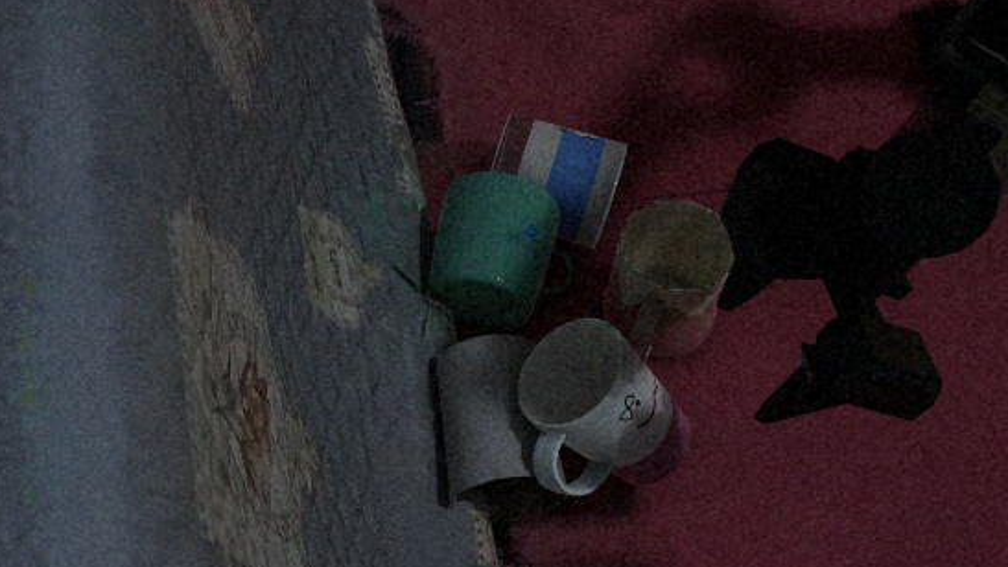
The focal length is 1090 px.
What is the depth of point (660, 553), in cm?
74.8
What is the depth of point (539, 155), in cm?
81.9
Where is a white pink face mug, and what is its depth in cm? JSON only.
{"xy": [555, 381], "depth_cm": 74.0}
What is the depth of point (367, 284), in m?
0.776
